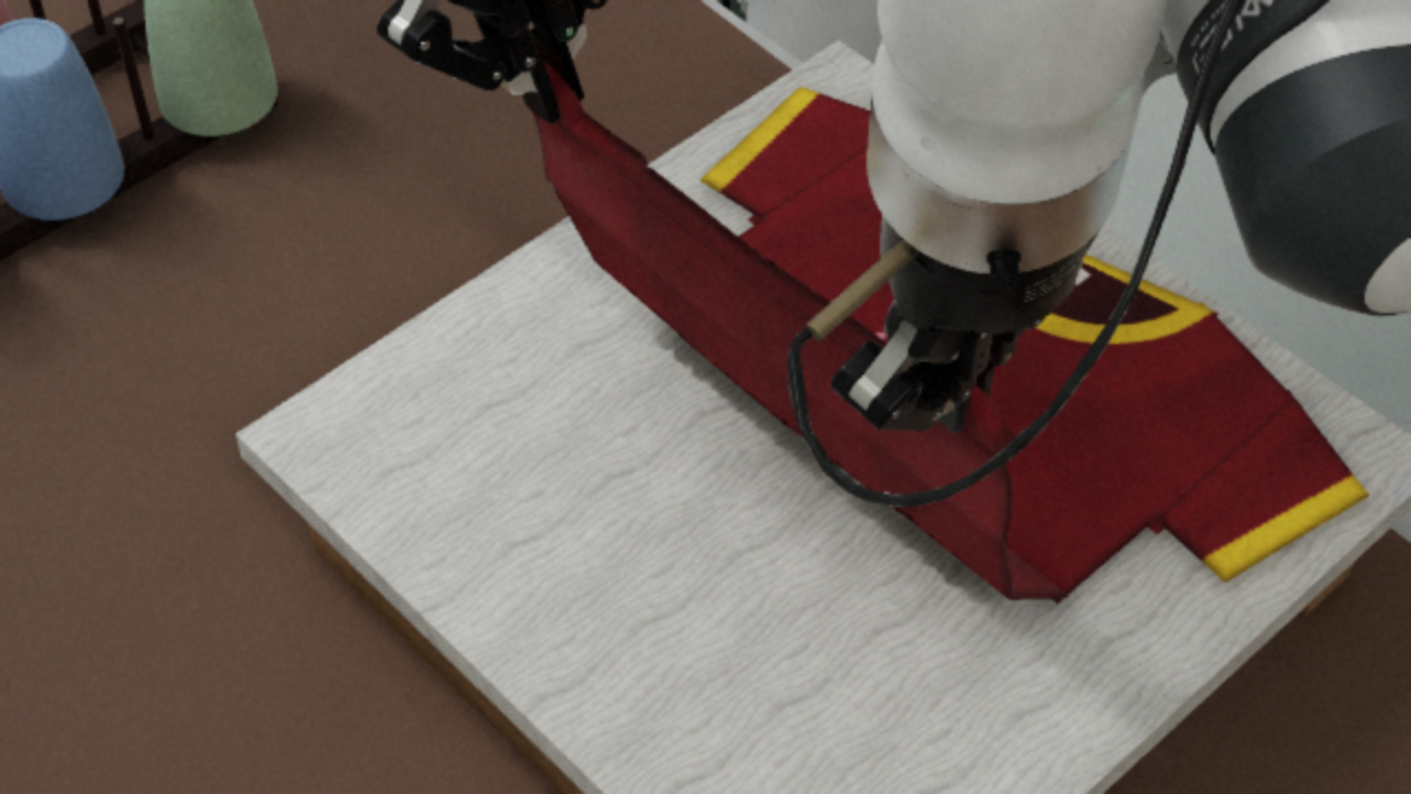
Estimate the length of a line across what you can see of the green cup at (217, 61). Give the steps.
Actual size ≈ 7.4 cm
Edges: (152, 73), (268, 53)
Size in pixels = √((268 - 152)² + (73 - 53)²) = 118 px
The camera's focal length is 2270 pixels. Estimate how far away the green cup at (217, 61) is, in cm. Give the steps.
Distance = focal length · actual size / size in pixels = 2270 · 7.4 / 118 = 142.4 cm
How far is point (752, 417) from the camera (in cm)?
120.3
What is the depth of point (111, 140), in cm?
140.9
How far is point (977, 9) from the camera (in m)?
0.646
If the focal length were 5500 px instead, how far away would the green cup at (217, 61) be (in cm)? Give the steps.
Distance = focal length · actual size / size in pixels = 5500 · 7.4 / 118 = 344.9 cm
